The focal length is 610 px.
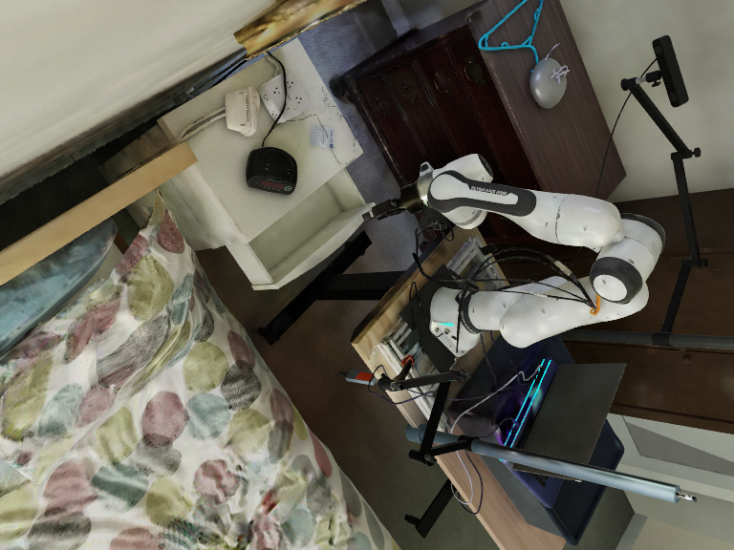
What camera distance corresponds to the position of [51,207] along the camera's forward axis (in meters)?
1.868

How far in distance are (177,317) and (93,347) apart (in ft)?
0.684

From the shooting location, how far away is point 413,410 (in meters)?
1.798

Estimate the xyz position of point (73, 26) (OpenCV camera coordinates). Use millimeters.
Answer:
(-202, -171, 418)

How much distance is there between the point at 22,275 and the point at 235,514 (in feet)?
3.099

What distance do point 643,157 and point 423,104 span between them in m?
0.876

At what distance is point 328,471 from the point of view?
2.015 meters

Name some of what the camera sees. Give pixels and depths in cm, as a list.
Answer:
- dresser drawer [460,113]: 217.0 cm
- white power strip [295,105]: 157.1 cm

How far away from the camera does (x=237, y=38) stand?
1058 millimetres

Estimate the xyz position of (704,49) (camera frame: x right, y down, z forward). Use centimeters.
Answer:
(109.5, -73.3, 196.9)

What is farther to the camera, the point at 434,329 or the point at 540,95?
the point at 540,95

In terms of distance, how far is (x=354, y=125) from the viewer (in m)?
2.580

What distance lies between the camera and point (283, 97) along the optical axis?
5.085 feet

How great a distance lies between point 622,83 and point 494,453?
102.5cm

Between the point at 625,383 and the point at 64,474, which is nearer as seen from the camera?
the point at 64,474

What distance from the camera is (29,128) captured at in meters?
0.774

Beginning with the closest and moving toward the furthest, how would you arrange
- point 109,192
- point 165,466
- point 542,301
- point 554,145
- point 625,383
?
point 109,192 → point 542,301 → point 165,466 → point 554,145 → point 625,383

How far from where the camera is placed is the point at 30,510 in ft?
4.757
